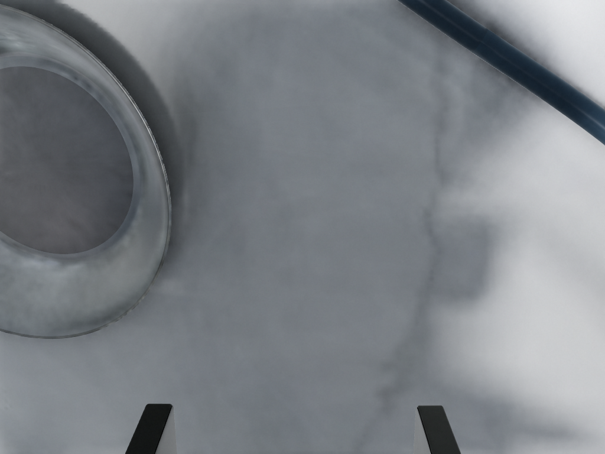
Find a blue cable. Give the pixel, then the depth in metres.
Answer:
(439, 12), 0.176 metres

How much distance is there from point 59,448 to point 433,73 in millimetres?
268

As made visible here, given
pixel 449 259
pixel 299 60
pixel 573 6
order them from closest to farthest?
pixel 573 6 → pixel 299 60 → pixel 449 259

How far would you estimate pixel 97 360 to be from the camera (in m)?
0.296

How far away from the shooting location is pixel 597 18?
196 mm

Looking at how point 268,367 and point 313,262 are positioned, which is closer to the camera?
point 313,262

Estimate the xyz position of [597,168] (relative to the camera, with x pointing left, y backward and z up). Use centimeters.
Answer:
(-10.2, -21.5, 2.0)

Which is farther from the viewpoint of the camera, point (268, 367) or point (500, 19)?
point (268, 367)

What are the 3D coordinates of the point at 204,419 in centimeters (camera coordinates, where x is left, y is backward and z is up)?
(4.7, -29.9, -9.3)

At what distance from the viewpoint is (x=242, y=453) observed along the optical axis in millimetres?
303

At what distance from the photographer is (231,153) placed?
239mm

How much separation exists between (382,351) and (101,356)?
134mm

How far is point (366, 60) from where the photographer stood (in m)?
0.215

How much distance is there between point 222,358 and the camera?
0.281 metres

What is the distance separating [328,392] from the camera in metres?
0.277

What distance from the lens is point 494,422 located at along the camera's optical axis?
10.50 inches

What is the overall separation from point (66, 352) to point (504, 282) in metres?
0.204

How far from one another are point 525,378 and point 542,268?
0.051m
